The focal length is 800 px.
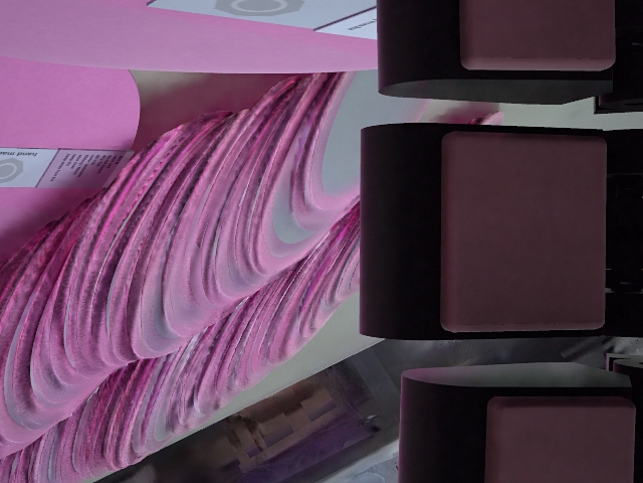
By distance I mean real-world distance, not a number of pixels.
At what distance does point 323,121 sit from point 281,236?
0.092 metres

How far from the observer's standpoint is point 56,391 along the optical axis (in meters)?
0.445

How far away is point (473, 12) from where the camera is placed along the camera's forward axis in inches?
3.61

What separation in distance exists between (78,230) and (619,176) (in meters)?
0.331

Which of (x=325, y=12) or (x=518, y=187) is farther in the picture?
(x=325, y=12)

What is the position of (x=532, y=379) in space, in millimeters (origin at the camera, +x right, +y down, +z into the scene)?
(26, 17, 100)

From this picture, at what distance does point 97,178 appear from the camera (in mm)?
411

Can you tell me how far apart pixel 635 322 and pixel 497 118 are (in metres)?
0.595

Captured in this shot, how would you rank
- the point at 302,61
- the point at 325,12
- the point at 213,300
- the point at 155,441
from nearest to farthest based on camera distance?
the point at 325,12, the point at 302,61, the point at 213,300, the point at 155,441

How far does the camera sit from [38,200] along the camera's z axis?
0.400m

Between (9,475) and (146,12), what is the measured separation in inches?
19.06

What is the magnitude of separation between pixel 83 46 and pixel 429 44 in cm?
12.5

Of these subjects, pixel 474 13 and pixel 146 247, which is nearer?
pixel 474 13

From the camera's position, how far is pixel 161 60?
215 millimetres

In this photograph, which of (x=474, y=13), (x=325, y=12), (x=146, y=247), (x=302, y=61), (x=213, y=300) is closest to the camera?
(x=474, y=13)

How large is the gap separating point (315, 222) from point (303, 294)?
0.368ft

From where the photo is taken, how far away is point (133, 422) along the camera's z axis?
1.765 feet

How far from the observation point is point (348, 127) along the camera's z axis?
467 mm

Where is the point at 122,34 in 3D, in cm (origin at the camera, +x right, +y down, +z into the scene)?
(-4.6, -4.7, 18.3)

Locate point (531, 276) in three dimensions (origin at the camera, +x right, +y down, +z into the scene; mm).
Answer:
(25, 4, 96)

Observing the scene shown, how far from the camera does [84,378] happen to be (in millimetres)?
465

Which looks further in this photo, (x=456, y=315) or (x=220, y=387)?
(x=220, y=387)

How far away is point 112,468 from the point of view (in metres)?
0.583
